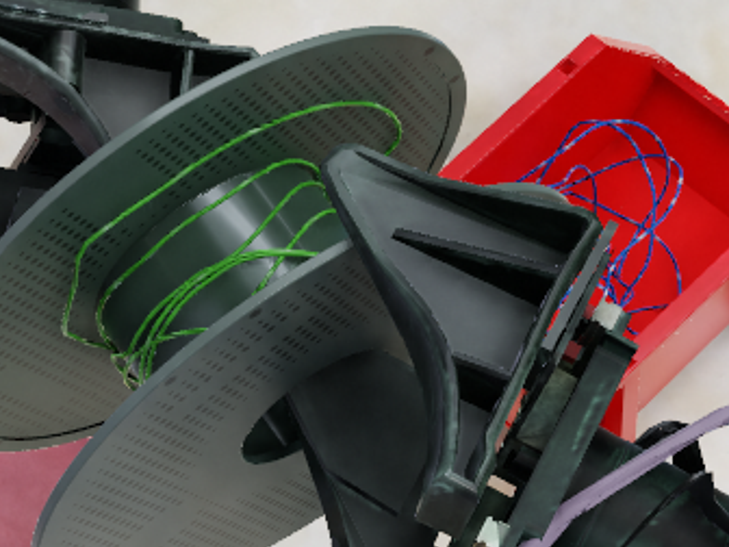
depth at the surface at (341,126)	0.864 m
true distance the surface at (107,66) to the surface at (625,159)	0.393 m
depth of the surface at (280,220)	0.842 m
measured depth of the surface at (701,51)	1.256 m
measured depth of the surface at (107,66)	0.887 m
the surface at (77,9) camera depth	0.869 m
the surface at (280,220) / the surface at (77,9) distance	0.097 m
